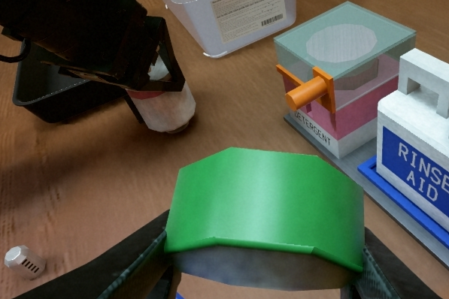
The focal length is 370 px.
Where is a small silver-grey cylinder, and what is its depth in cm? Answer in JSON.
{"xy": [25, 262], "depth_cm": 32.1}
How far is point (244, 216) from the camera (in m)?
0.074
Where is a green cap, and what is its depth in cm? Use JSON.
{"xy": [293, 240], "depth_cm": 7.2}
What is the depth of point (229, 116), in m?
0.437
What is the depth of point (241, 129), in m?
0.417
